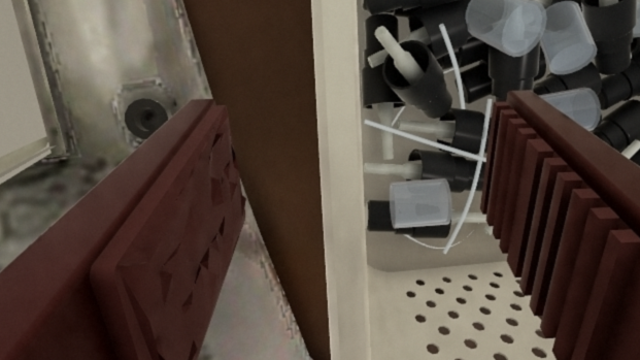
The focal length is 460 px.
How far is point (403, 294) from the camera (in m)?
0.17
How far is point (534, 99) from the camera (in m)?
0.07
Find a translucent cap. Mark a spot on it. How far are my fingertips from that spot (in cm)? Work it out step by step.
Where the fingertips would meet: at (364, 159), depth: about 8.0 cm
Translucent cap: at (563, 23), depth: about 16.8 cm
Forward = object depth - fingertip depth = 16.8 - 8.0 = 8.8 cm
Right of the fingertips: about 7.0 cm
Down from the fingertips: about -5.9 cm
Distance = sqrt(forward^2 + right^2 + down^2) = sqrt(8.8^2 + 7.0^2 + (-5.9)^2) = 12.7 cm
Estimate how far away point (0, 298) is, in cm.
3.4
